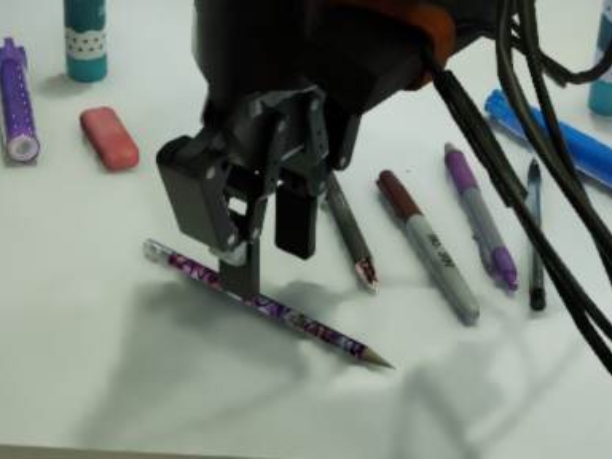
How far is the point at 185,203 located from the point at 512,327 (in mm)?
199

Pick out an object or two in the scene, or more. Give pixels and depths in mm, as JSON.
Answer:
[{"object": "thin pencil", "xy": [368, 353], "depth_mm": 872}, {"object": "thick purple marker", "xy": [18, 147], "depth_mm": 1009}, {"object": "dark grey writing utensil", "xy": [353, 228], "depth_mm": 954}, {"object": "blue marker", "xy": [596, 164], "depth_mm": 1012}, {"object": "grey marker", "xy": [459, 287], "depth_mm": 912}, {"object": "glue stick", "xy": [83, 29], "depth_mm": 1069}]

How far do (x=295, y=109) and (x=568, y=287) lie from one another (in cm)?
22.3

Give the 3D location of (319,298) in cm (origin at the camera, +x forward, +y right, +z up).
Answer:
(91.9, 0.7, -3.7)

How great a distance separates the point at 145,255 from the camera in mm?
944

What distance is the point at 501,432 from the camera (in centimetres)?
83.7

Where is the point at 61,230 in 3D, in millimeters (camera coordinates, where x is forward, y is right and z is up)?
(961, -135, 0)

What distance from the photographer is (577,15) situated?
119.6cm

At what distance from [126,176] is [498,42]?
0.481 metres

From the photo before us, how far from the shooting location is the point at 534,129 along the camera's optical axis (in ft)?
1.738

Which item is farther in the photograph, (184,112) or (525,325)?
(184,112)

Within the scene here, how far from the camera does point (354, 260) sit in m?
0.936

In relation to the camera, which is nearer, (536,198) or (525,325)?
(525,325)

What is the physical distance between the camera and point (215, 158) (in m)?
0.794

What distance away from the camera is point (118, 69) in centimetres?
110.9

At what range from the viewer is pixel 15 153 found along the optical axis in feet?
3.311

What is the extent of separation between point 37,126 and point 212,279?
19.3cm

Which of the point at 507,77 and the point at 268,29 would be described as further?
the point at 268,29
